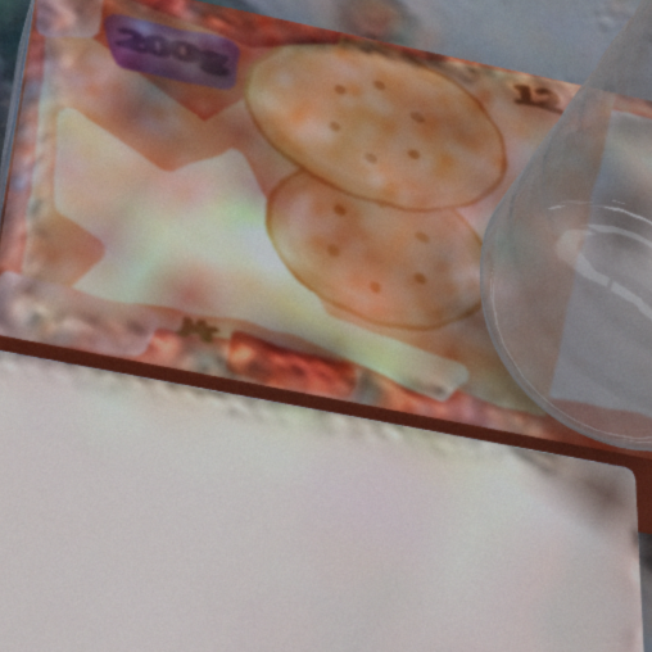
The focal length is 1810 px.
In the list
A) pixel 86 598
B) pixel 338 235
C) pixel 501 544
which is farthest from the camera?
pixel 338 235

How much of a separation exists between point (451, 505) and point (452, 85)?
0.325ft

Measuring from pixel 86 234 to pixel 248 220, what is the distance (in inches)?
1.33

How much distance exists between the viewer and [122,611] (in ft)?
1.051

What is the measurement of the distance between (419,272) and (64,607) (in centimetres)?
10.3

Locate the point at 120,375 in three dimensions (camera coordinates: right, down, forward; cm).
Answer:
(-3.9, 0.9, 34.1)

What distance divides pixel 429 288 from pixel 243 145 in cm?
4.8

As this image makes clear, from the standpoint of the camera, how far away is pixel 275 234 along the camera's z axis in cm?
36.6

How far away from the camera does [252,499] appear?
337 mm

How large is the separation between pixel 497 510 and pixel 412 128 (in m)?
0.087

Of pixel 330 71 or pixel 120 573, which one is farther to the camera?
pixel 330 71

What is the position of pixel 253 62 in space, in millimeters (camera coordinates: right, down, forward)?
(-15, -56, 384)

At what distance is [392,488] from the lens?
34.6 centimetres

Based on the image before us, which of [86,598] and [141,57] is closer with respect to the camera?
[86,598]

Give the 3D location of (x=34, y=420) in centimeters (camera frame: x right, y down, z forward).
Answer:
(-5.4, 1.7, 33.2)

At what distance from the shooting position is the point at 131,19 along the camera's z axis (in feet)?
1.248

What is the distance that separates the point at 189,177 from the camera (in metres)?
0.366

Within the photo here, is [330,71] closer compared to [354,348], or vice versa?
[354,348]

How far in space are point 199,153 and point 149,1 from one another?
1.53 inches

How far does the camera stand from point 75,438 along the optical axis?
333mm

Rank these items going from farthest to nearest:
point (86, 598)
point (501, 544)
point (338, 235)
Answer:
point (338, 235), point (501, 544), point (86, 598)

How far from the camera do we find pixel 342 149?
380 millimetres

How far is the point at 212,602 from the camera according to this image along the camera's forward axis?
1.069 feet
